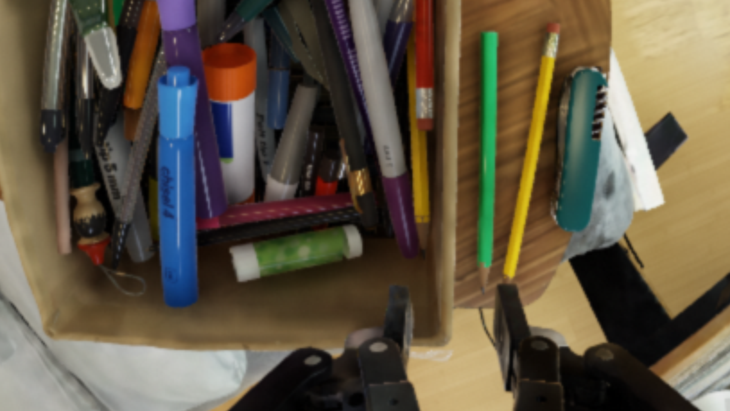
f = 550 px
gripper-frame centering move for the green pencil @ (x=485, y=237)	25 mm to the right, 21 mm down
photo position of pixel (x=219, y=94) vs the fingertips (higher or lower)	higher
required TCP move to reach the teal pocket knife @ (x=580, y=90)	71 mm to the right, 67 mm up, 104 mm forward
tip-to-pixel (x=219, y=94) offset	101 mm to the left, 73 mm up, 59 mm forward
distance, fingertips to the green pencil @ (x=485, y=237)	121 mm
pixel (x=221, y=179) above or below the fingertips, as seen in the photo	above
